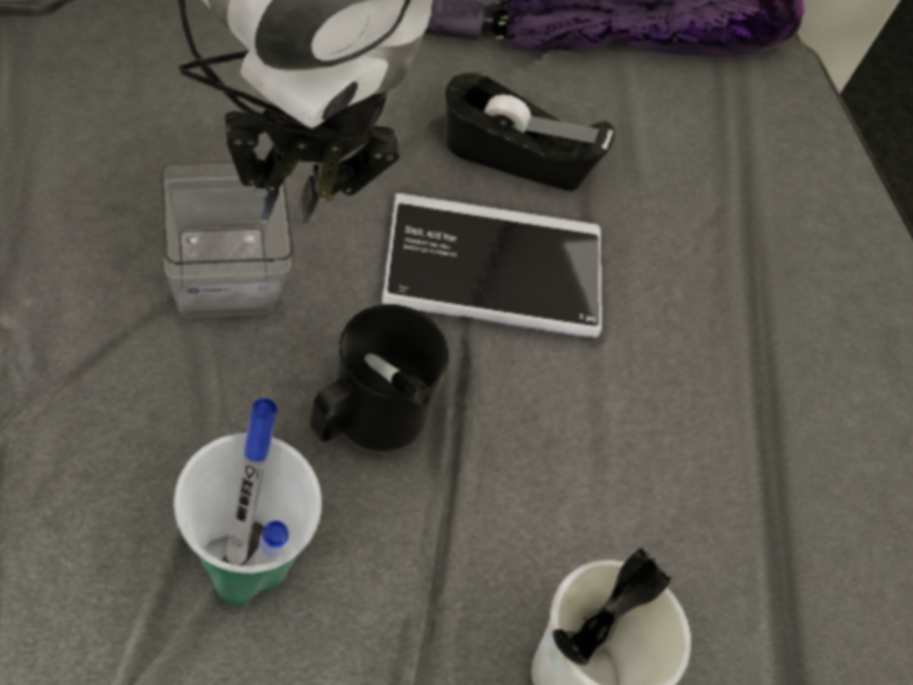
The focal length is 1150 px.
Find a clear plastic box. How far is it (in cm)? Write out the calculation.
Pixel: (200, 297)
Edges: (171, 289), (281, 289)
Size in the image = 281 - 171 = 110 px
Real size ≈ 9.1 cm
Depth = focal length · real size / size in the image = 1150 · 9.1 / 110 = 95.1 cm
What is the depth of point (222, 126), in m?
1.12
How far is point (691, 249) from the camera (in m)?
1.07
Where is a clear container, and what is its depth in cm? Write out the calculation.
Pixel: (225, 205)
Edges: (163, 220), (288, 215)
Size in the image = √((288 - 163)² + (220 - 215)²) = 125 px
Real size ≈ 10.1 cm
Depth = focal length · real size / size in the image = 1150 · 10.1 / 125 = 92.9 cm
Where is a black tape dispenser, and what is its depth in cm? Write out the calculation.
Pixel: (576, 149)
Edges: (445, 106), (597, 163)
Size in the image = √((597 - 445)² + (163 - 106)²) = 162 px
Real size ≈ 14.9 cm
Depth = focal length · real size / size in the image = 1150 · 14.9 / 162 = 105.8 cm
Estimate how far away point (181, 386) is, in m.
0.95
